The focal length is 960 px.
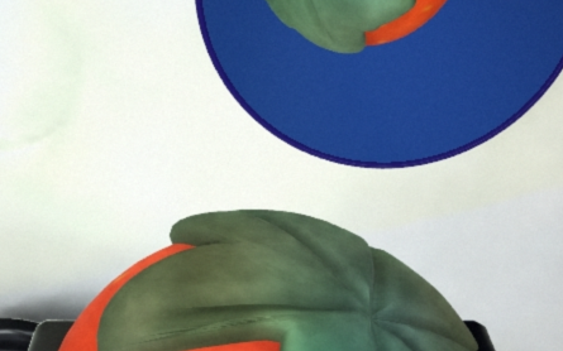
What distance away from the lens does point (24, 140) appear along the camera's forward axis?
0.920 feet

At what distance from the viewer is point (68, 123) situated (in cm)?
27.9

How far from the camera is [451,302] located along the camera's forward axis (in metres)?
0.309

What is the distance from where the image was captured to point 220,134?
0.928ft

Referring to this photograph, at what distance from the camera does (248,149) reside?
0.285 m

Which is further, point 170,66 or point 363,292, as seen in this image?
point 170,66

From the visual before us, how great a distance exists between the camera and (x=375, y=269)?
0.111m

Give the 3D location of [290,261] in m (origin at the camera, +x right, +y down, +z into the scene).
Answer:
(0.001, 0.009, 0.102)

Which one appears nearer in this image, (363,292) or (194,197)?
(363,292)

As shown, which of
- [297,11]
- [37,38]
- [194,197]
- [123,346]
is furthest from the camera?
[194,197]

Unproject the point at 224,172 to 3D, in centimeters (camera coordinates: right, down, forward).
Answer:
(-1.7, -0.1, 28.8)

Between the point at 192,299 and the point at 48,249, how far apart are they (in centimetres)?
20.8

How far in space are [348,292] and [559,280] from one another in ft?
0.732

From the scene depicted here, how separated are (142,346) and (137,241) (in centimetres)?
20.3

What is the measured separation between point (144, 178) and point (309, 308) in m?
0.194

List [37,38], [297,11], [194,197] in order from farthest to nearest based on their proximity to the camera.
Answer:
[194,197], [37,38], [297,11]

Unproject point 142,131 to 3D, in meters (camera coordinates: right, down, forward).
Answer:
(-0.041, -0.013, 0.281)

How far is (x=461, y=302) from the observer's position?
0.309 m

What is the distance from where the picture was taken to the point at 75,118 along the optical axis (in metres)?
0.279

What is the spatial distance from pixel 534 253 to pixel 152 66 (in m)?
0.132

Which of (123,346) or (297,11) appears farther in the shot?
(297,11)

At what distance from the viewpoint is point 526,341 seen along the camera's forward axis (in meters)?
0.316

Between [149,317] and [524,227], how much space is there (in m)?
0.222
